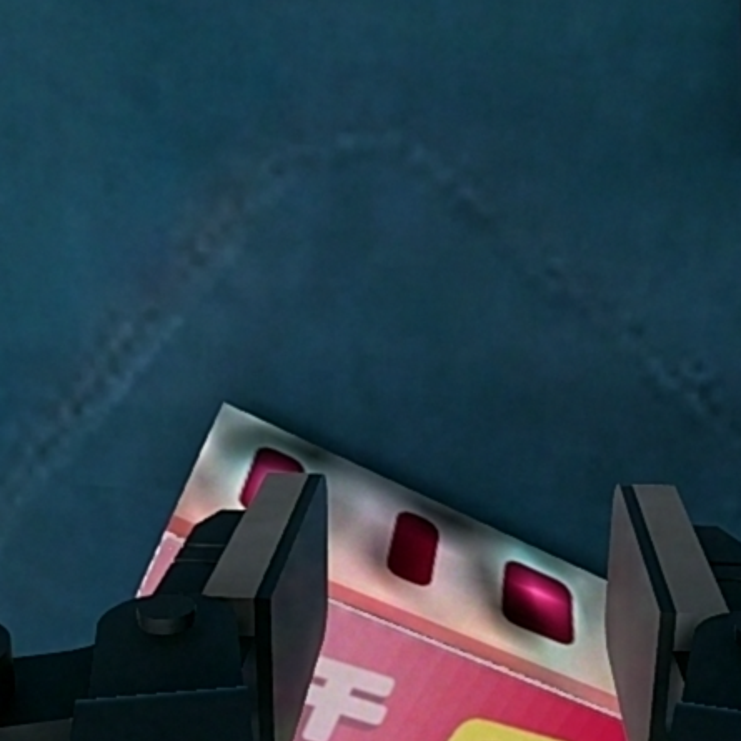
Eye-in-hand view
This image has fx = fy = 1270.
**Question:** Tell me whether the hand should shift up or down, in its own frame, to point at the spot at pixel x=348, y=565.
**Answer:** down

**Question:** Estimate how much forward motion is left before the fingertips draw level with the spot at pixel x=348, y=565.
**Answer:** 68 millimetres

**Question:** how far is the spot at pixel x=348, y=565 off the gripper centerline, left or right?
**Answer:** left by 23 millimetres

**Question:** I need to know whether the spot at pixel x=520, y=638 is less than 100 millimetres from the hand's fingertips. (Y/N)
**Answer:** Y

